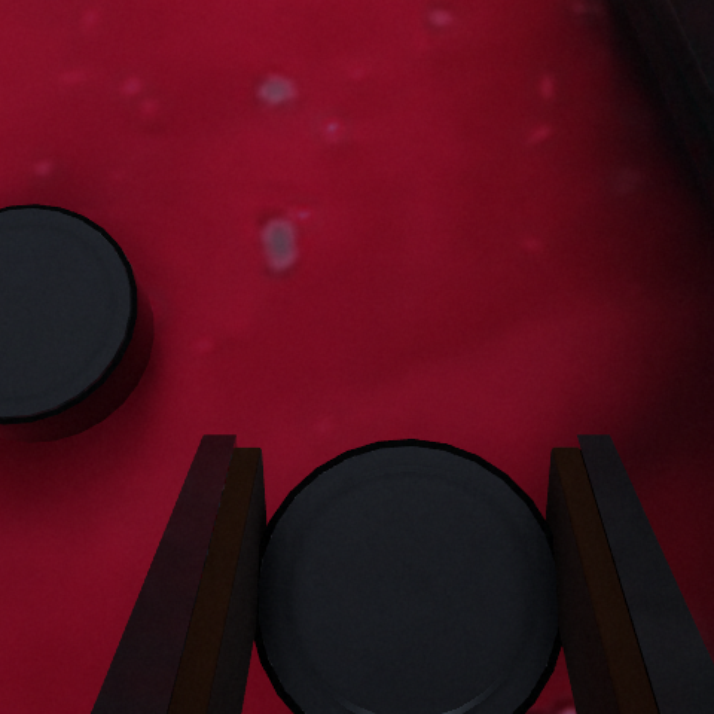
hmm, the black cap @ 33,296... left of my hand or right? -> Left.
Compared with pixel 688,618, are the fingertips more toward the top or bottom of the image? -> Top.
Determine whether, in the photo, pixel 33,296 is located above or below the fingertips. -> Above.
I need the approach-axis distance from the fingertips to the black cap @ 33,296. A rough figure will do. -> About 4 cm.
